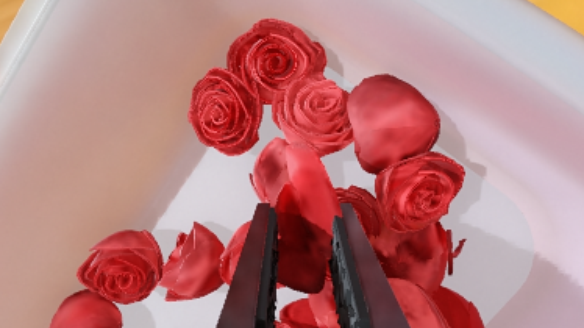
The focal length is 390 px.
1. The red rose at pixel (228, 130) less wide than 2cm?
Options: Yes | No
No
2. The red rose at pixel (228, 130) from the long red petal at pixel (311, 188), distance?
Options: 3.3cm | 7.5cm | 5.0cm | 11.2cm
5.0cm
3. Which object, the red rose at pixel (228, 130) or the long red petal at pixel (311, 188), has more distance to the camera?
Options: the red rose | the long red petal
the red rose
